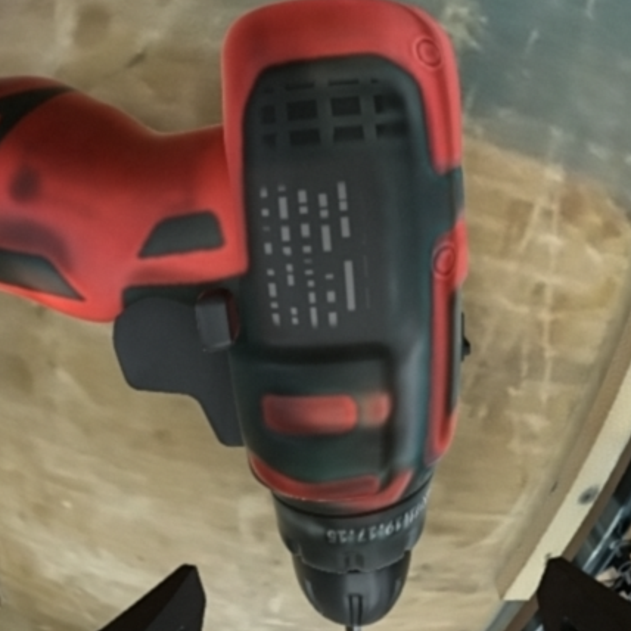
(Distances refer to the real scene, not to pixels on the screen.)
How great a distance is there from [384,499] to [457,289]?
0.06 meters

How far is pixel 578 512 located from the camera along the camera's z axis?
159 mm

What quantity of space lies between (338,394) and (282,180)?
46 mm

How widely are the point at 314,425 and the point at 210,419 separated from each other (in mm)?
36

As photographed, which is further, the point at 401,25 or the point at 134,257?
the point at 134,257

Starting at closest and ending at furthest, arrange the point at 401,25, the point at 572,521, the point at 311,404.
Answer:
the point at 401,25 < the point at 311,404 < the point at 572,521

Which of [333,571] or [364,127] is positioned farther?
[333,571]

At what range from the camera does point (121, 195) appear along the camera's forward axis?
0.10m

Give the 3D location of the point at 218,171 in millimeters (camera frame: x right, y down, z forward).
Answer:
(-22, -31, 98)

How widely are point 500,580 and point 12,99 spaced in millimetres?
259

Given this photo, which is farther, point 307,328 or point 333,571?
point 333,571

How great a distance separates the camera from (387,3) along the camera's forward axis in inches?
3.15

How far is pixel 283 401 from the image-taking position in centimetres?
10.3

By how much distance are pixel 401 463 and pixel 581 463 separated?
0.10 metres

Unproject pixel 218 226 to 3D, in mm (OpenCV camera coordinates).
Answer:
(-22, -19, 100)

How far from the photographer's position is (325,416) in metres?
0.10

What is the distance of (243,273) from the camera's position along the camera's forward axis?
4.04 inches

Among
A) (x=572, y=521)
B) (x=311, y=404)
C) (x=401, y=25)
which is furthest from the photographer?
(x=572, y=521)

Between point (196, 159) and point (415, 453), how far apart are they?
0.280 ft

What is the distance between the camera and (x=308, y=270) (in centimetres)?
9.4

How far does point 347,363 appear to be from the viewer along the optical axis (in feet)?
0.32

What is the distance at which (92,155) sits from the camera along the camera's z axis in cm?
9.7

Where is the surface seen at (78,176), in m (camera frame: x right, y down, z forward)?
(-0.057, -0.031, 0.097)
